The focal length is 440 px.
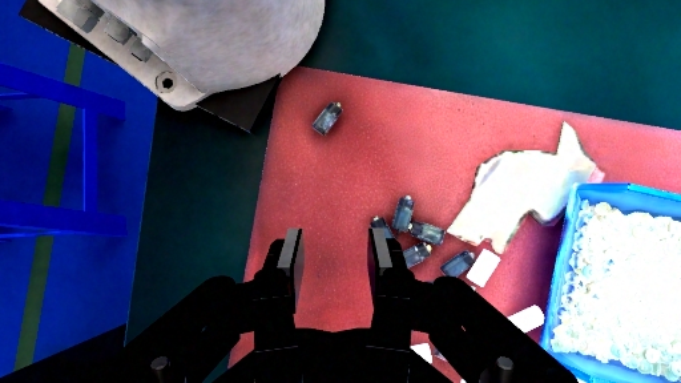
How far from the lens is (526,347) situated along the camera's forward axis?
129 millimetres

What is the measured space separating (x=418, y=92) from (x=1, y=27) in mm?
1289

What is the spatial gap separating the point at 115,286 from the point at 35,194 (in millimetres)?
311

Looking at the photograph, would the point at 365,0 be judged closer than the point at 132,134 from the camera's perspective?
Yes

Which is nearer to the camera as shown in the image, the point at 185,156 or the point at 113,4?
the point at 113,4

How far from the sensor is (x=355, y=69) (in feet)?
1.122

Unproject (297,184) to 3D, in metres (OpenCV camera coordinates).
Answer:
(-0.033, -0.006, 0.334)

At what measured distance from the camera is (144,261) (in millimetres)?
335

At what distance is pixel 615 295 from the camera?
0.307m

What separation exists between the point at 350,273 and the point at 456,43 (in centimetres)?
19.5

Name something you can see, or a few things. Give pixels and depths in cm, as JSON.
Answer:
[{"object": "white scrap", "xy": [573, 169], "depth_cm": 32.6}, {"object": "small dark block", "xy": [452, 270], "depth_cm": 31.6}]

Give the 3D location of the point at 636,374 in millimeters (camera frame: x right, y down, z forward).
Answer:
(196, 121, 291)

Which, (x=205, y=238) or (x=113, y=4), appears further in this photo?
(x=205, y=238)

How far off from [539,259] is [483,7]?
198 mm

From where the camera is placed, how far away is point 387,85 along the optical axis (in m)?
0.338

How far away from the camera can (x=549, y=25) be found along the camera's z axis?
1.116 ft

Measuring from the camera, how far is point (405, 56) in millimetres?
342

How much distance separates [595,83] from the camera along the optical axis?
0.336 meters
